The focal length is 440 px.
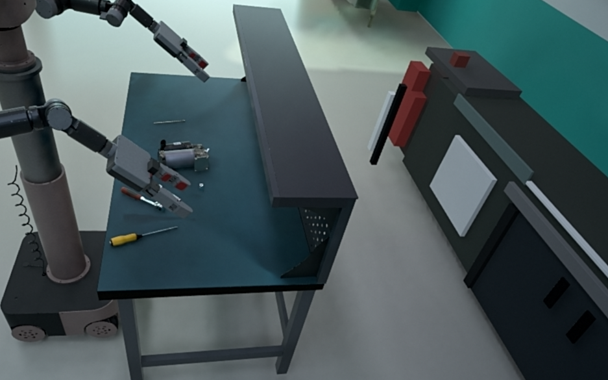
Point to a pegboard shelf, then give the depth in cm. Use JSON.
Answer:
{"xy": [287, 157], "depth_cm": 139.6}

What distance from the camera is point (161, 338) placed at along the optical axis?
2.110m

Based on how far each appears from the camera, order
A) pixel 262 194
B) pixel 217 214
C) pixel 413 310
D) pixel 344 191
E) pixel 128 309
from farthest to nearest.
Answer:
pixel 413 310 → pixel 262 194 → pixel 217 214 → pixel 128 309 → pixel 344 191

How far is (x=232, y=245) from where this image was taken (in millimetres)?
1629

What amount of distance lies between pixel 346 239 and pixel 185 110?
1308 mm

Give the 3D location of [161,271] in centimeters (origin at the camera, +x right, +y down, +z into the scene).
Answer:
(-49.3, 28.2, 147.9)

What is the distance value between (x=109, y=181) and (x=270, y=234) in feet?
5.425

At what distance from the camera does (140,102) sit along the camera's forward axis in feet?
7.304

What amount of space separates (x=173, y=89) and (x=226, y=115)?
361 mm

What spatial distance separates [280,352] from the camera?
6.465ft

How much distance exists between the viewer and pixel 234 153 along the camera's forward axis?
205.5 centimetres

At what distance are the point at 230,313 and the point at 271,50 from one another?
1.338 meters

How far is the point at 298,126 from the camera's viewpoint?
5.064 feet

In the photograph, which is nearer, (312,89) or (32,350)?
(312,89)

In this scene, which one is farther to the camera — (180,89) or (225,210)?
(180,89)

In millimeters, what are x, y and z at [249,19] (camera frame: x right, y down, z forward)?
(-276, -846, 2200)

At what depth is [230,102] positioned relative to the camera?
2384 mm

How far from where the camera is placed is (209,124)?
2197mm
